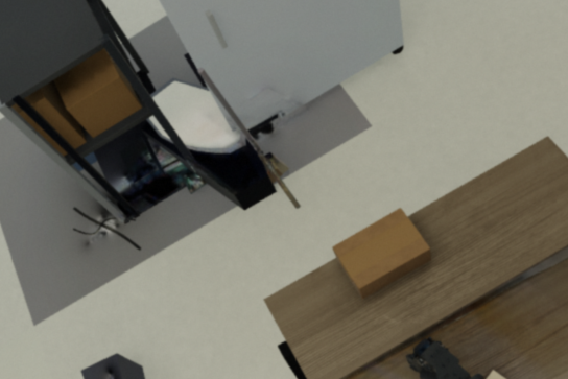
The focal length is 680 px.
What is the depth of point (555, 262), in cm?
132.8
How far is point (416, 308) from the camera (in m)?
1.250
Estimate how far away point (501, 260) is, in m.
1.235
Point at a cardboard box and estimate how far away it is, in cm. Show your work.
Position in the image: (382, 262)
Endpoints: (346, 273), (418, 232)
Size in pixels = sqrt((418 - 346)^2 + (273 - 232)^2) = 83 px
True size: about 15.1 cm
Distance from the camera = focal length * true size / size in pixels = 680 * 15.1 / 83 = 123.7 cm
